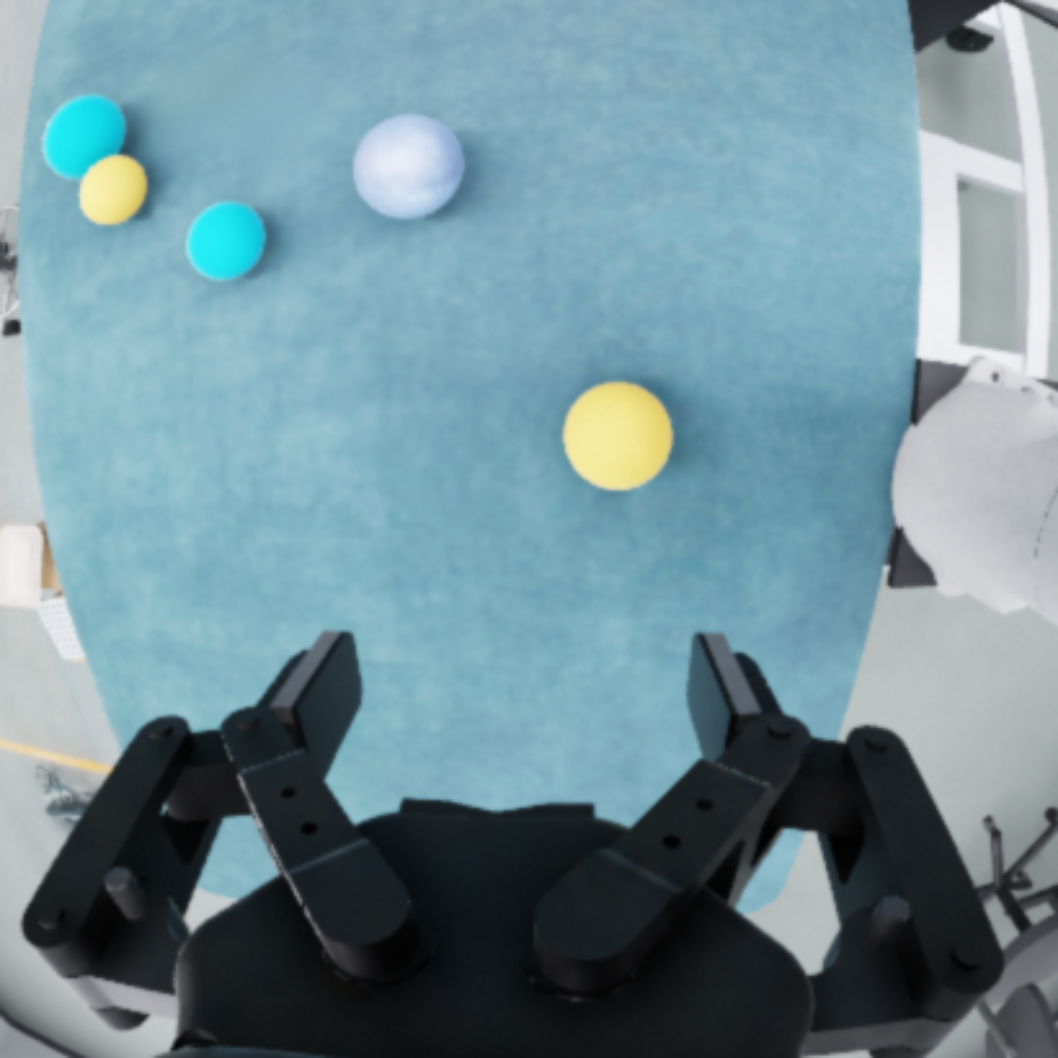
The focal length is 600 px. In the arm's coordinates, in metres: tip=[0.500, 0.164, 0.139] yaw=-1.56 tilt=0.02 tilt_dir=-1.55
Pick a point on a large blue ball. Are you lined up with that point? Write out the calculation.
Large blue ball: at (83, 140)
Where the gripper would land: (539, 462)
Offset right in the picture ≈ -0.298 m
Offset up in the picture ≈ 0.248 m
Picture right, in the arm's axes = (cos(yaw), sin(yaw)) = (cos(-1.56), sin(-1.56)) = (0.011, -1.000)
Picture up, in the arm's axes = (-sin(yaw), cos(yaw)) = (1.000, 0.011)
Move = offset right × picture right + offset up × picture up = -0.298 × (0.011, -1.000) + 0.248 × (1.000, 0.011) = (0.245, 0.301) m
New position = tip + move = (0.500, 0.164) + (0.245, 0.301) = (0.745, 0.465) m
Distance to move = √(0.245² + 0.301²) = 0.388 m
Lined up (within 0.02 m)? 0.388 ≥ 0.02, so no
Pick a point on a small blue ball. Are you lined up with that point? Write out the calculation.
Small blue ball: at (228, 249)
Where the gripper would land: (539, 462)
Offset right in the picture ≈ -0.180 m
Offset up in the picture ≈ 0.146 m
Picture right, in the arm's axes = (cos(yaw), sin(yaw)) = (cos(-1.56), sin(-1.56)) = (0.011, -1.000)
Picture up, in the arm's axes = (-sin(yaw), cos(yaw)) = (1.000, 0.011)
Move = offset right × picture right + offset up × picture up = -0.180 × (0.011, -1.000) + 0.146 × (1.000, 0.011) = (0.144, 0.182) m
New position = tip + move = (0.500, 0.164) + (0.144, 0.182) = (0.644, 0.346) m
Distance to move = √(0.144² + 0.182²) = 0.232 m
Lined up (within 0.02 m)? 0.232 ≥ 0.02, so no
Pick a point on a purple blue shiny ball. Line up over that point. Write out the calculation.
Purple blue shiny ball: at (406, 148)
Where the gripper would land: (539, 462)
Offset right in the picture ≈ -0.067 m
Offset up in the picture ≈ 0.185 m
Picture right, in the arm's axes = (cos(yaw), sin(yaw)) = (cos(-1.56), sin(-1.56)) = (0.011, -1.000)
Picture up, in the arm's axes = (-sin(yaw), cos(yaw)) = (1.000, 0.011)
Move = offset right × picture right + offset up × picture up = -0.067 × (0.011, -1.000) + 0.185 × (1.000, 0.011) = (0.184, 0.069) m
New position = tip + move = (0.500, 0.164) + (0.184, 0.069) = (0.684, 0.233) m
Distance to move = √(0.184² + 0.069²) = 0.197 m
Already lined up (within 0.02 m)? 0.197 ≥ 0.02, so no
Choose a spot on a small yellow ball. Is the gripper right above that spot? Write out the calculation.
Small yellow ball: at (104, 199)
Where the gripper would land: (539, 462)
Offset right in the picture ≈ -0.281 m
Offset up in the picture ≈ 0.201 m
Picture right, in the arm's axes = (cos(yaw), sin(yaw)) = (cos(-1.56), sin(-1.56)) = (0.011, -1.000)
Picture up, in the arm's axes = (-sin(yaw), cos(yaw)) = (1.000, 0.011)
Move = offset right × picture right + offset up × picture up = -0.281 × (0.011, -1.000) + 0.201 × (1.000, 0.011) = (0.198, 0.283) m
New position = tip + move = (0.500, 0.164) + (0.198, 0.283) = (0.698, 0.447) m
Distance to move = √(0.198² + 0.283²) = 0.345 m
Lined up (within 0.02 m)? 0.345 ≥ 0.02, so no
